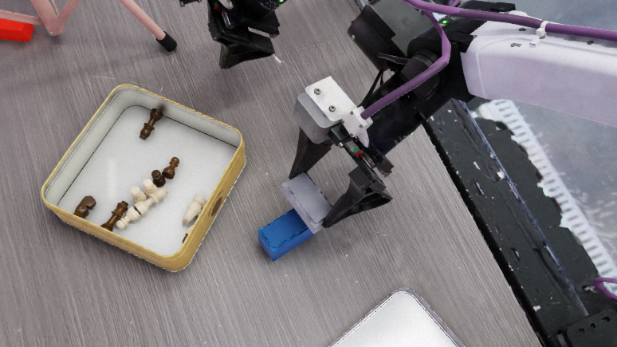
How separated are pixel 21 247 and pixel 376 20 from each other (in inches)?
19.39

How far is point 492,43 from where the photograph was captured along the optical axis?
0.438 m

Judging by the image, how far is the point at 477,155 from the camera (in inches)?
30.35

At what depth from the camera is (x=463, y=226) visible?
2.385 feet

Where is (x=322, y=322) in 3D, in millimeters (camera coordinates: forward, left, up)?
(667, -16, -174)

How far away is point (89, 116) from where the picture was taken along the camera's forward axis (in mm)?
771

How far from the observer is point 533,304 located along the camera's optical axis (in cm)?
68.7

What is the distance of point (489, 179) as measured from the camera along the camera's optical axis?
2.479 feet

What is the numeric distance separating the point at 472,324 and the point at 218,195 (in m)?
0.339

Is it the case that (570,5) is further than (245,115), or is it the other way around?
(570,5)

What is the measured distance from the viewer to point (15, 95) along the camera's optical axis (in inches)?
30.69

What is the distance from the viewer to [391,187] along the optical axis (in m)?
0.746

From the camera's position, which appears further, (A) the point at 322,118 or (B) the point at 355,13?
(B) the point at 355,13

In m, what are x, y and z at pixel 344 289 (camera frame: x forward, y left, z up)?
(0.686, -0.044, -0.139)

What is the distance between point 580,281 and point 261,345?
1.303 feet

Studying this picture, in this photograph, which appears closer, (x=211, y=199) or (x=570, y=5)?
(x=211, y=199)

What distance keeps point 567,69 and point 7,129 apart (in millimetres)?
680
